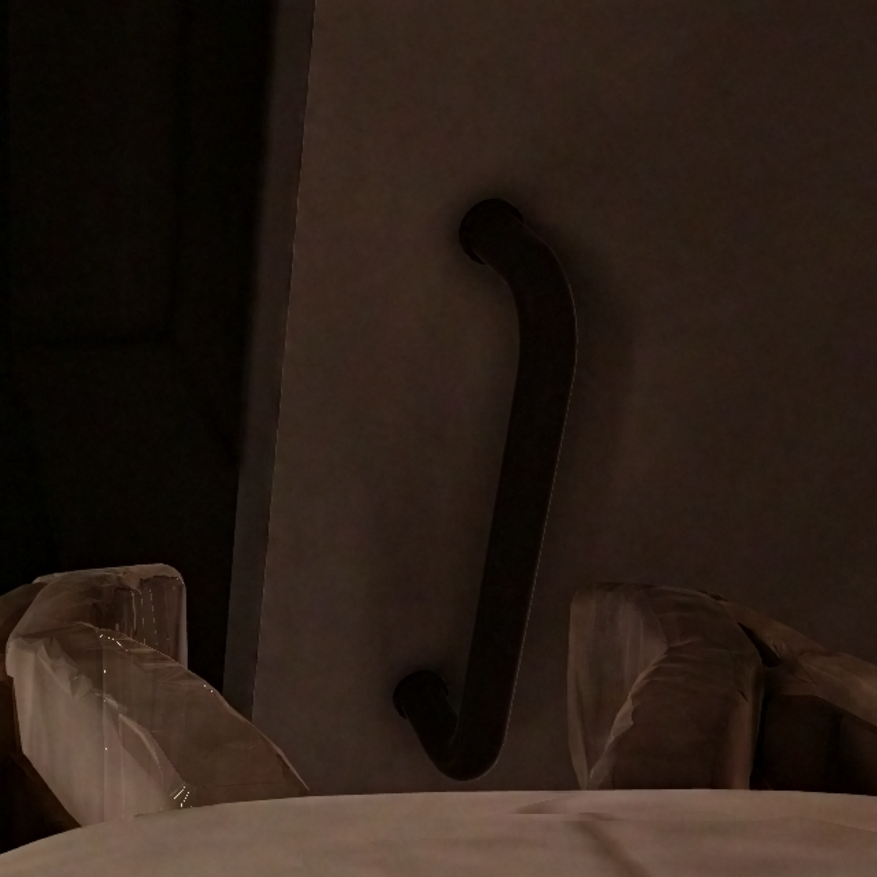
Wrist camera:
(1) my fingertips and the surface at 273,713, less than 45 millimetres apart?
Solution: no
